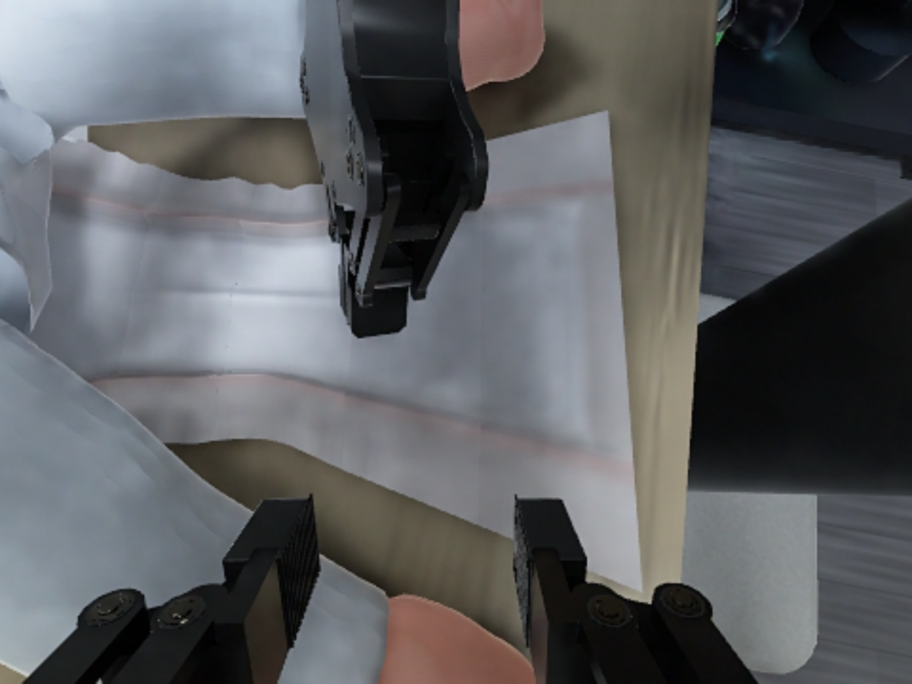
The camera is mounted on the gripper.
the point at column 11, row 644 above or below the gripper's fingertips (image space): below
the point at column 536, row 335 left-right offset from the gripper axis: right by 4.0 cm
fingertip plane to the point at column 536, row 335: 10.6 cm
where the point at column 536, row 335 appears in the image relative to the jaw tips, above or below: above
